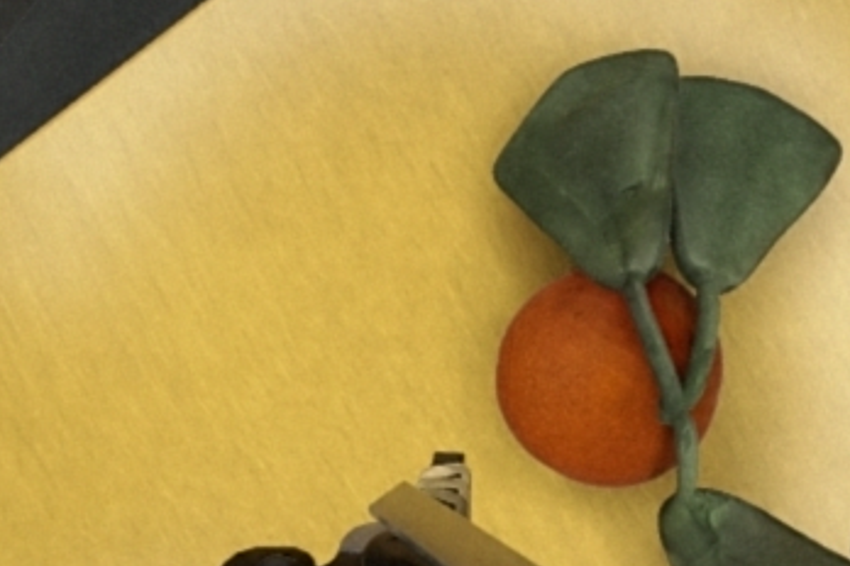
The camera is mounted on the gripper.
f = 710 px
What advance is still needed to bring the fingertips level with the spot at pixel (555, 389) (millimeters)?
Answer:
Looks like 52 mm.
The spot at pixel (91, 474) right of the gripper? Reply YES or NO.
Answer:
NO
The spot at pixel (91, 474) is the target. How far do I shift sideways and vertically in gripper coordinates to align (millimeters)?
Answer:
Move 206 mm to the left and 55 mm down.
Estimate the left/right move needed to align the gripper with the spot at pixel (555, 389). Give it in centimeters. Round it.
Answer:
Estimate: 2 cm to the left.
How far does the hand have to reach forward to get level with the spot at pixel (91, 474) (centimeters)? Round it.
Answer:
Approximately 11 cm.
